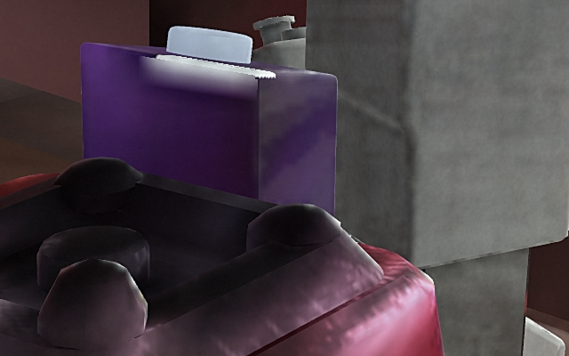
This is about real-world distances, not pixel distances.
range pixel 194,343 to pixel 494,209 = 0.985 m
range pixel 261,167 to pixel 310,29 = 0.843 m
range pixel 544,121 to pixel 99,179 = 0.913 m
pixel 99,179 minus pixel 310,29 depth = -0.905 m
